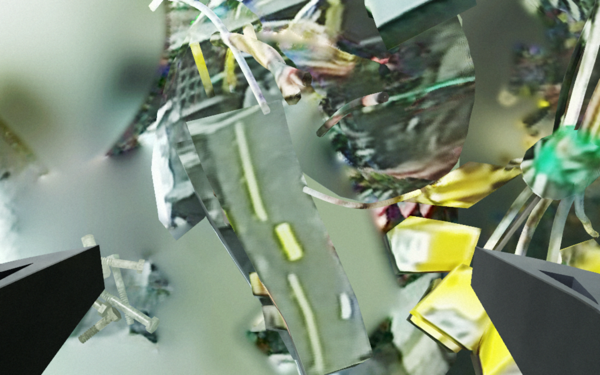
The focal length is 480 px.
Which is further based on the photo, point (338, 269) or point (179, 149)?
point (179, 149)

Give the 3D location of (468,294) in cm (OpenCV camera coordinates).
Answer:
(7.9, 5.0, 22.7)

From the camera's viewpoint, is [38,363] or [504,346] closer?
[38,363]

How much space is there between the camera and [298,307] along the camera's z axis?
230mm

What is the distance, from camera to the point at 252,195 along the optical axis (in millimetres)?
230

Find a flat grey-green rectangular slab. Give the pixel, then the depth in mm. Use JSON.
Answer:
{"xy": [296, 268], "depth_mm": 230}

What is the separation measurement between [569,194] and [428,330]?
3.84 inches

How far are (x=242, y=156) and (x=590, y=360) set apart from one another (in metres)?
0.182

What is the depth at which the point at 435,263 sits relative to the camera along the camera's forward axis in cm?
24.3

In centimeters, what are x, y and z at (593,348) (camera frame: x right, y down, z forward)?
(4.4, 2.4, 7.3)

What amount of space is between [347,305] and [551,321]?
15.2 cm

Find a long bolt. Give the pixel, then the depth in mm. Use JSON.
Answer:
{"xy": [117, 302], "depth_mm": 309}

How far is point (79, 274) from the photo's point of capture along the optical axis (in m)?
0.105

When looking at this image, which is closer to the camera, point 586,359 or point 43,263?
point 586,359

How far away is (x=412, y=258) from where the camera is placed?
245 millimetres

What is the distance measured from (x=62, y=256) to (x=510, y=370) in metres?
0.197

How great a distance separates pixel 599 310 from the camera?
0.073 meters

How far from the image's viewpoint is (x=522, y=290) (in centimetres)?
9.3

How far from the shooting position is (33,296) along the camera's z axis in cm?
9.0
